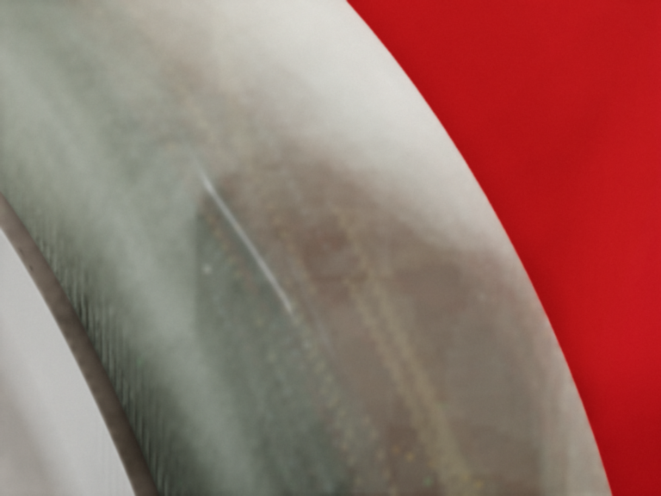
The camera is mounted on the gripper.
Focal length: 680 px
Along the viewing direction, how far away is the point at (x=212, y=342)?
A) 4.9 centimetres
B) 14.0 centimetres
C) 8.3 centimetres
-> A) 4.9 centimetres
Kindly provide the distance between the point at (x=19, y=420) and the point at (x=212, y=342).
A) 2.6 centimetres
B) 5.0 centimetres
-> B) 5.0 centimetres
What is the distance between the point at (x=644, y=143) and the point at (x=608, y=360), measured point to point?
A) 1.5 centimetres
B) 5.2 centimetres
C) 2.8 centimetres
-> C) 2.8 centimetres
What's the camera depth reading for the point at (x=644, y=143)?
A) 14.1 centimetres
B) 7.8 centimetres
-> B) 7.8 centimetres
